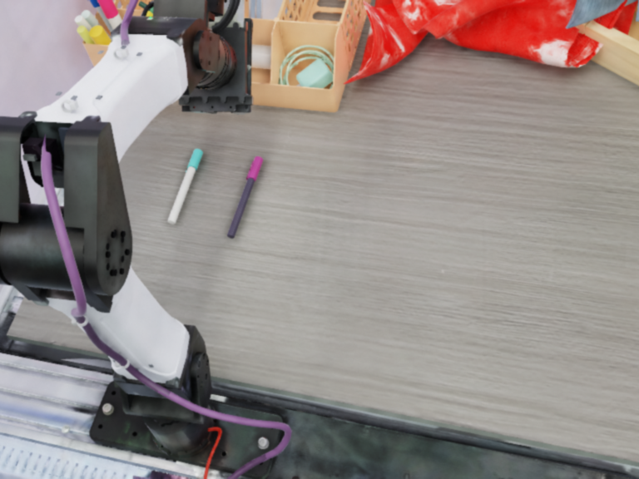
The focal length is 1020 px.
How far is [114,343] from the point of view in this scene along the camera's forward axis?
85.2 centimetres

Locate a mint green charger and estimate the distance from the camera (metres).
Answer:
[319, 74], 1.263 metres

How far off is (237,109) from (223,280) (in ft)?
0.67

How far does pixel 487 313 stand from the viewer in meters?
1.10

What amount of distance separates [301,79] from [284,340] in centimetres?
34.8

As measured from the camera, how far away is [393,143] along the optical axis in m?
1.24

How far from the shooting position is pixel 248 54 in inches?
43.04

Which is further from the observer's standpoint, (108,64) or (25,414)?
(25,414)

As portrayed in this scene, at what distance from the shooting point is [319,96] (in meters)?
1.26

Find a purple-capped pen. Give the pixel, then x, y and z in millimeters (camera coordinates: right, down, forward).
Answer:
(245,197), at (-88, -50, 1217)

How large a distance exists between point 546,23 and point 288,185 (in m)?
0.37

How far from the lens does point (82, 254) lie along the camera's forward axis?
71.5cm

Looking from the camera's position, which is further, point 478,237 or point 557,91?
point 557,91

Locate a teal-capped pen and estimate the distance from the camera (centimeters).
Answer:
(171, 217), 121.5 centimeters

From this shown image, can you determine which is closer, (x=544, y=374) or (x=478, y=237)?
(x=544, y=374)

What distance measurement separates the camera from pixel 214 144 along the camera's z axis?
128.1cm

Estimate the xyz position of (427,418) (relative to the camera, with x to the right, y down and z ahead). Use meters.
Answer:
(0.110, 0.182, 1.044)

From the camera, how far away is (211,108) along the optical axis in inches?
42.68

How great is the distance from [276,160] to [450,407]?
1.269 feet

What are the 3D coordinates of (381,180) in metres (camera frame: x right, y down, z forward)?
(0.073, -0.070, 1.214)
